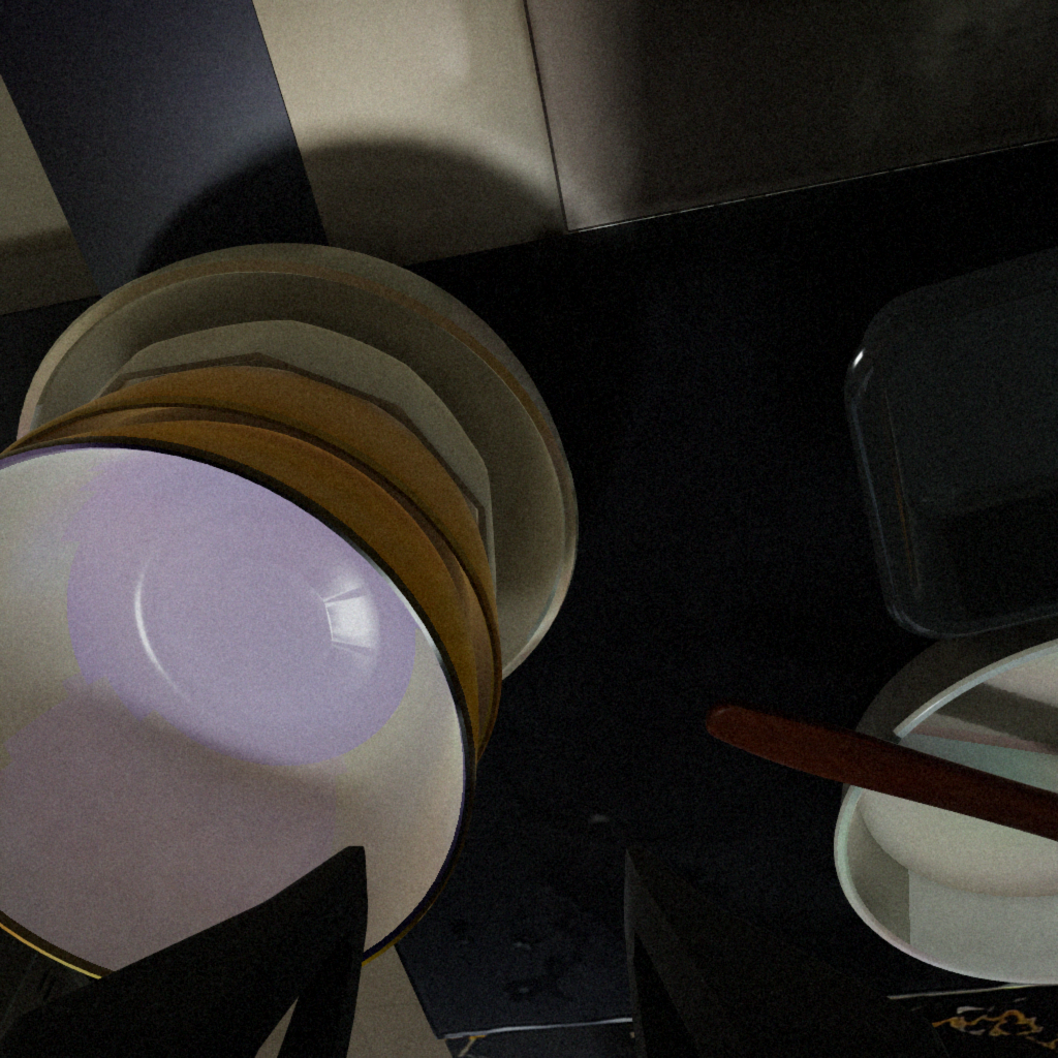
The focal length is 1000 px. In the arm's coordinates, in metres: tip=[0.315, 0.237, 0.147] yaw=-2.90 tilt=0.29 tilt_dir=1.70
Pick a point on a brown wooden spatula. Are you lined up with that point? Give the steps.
Brown wooden spatula: at (918, 784)
Where the gripper would land: (528, 428)
Error right in the picture ≈ 0.136 m
Error up in the picture ≈ -0.124 m
Picture right, in the arm's axes = (cos(yaw), sin(yaw)) = (cos(-2.90), sin(-2.90)) = (-0.971, -0.239)
Picture up, in the arm's axes = (-sin(yaw), cos(yaw)) = (0.239, -0.971)
Move = error right · picture right + error up · picture up = 0.136 · (-0.971, -0.239) + (-0.124) · (0.239, -0.971) = (-0.162, 0.088) m
Target = tip + move = (0.315, 0.237) + (-0.162, 0.088) = (0.153, 0.325) m
Distance to move = √((-0.162)² + 0.088²) = 0.184 m
Lined up (within 0.02 m)? 0.184 ≥ 0.02, so no
